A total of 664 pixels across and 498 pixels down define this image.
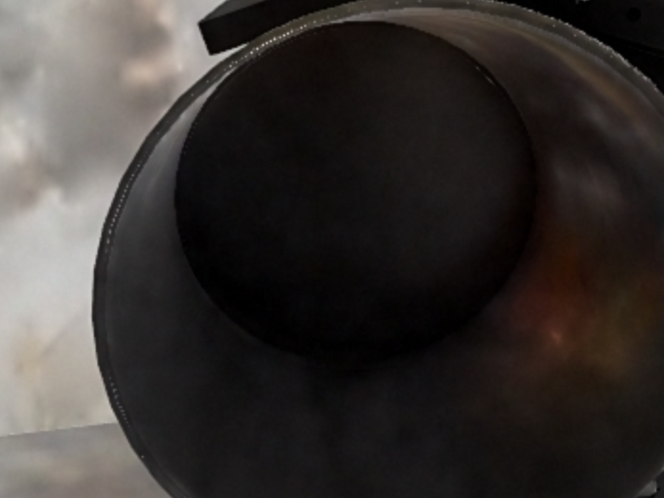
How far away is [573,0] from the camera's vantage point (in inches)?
10.97

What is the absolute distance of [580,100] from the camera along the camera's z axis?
0.923 ft

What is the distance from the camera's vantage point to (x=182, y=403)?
28.4cm

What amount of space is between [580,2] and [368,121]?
0.058 meters

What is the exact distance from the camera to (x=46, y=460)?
0.598 metres

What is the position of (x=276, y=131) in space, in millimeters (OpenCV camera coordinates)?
(-11, -23, 323)

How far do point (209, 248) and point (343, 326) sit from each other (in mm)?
32

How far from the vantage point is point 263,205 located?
328 millimetres

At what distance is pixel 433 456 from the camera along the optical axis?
0.300 metres

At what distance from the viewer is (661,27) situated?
0.277m

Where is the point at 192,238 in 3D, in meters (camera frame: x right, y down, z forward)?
(-0.028, -0.002, 0.329)

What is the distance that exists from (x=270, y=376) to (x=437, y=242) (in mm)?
44

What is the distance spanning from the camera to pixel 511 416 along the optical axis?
0.987ft
